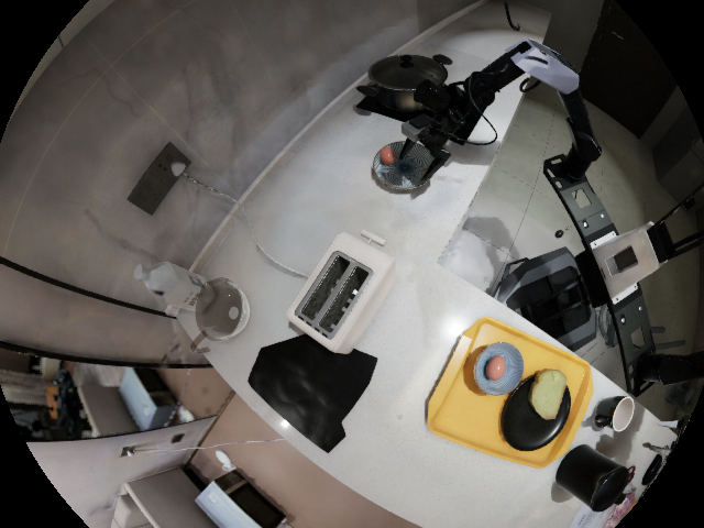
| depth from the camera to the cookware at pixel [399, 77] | 670 millimetres |
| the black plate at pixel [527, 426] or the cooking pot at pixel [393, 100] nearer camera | the black plate |
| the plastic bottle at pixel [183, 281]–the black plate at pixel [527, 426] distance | 936 millimetres |
